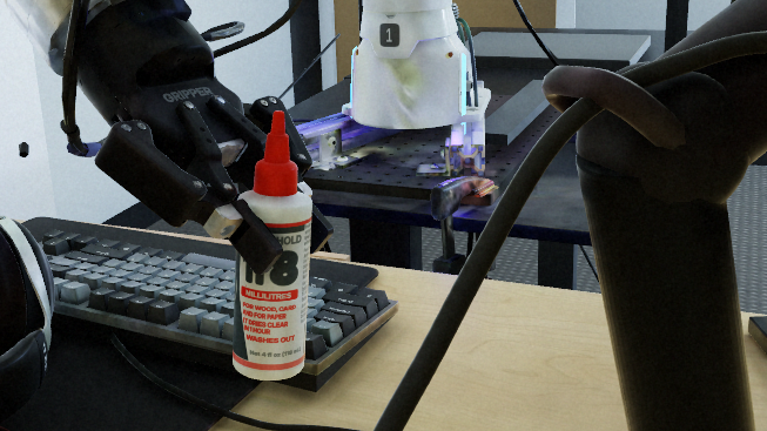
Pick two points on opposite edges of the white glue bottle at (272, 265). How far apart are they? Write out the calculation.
Actual span ≈ 10.4 cm
Edges: (268, 380), (275, 196)
Span in the image = √((275 − 268)² + (380 − 196)²) = 184 px
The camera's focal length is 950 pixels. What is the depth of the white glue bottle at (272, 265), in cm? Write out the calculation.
Depth = focal length × actual span / span in the image = 950 × 10.4 / 184 = 53.7 cm
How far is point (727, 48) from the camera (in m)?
0.27
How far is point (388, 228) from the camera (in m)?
1.17
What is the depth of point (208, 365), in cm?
68.8
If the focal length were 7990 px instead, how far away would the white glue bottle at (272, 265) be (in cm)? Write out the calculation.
Depth = focal length × actual span / span in the image = 7990 × 10.4 / 184 = 451.6 cm
